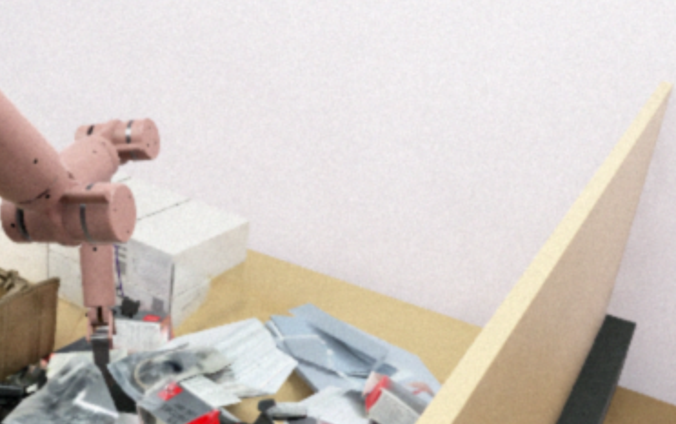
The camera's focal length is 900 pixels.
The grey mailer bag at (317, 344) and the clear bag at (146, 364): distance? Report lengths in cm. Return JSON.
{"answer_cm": 33.6}
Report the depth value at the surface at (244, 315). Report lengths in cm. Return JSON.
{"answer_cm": 155.1}
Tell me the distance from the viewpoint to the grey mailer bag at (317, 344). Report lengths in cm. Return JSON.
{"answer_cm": 139.9}
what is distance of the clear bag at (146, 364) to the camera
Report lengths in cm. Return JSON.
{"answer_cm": 113.9}
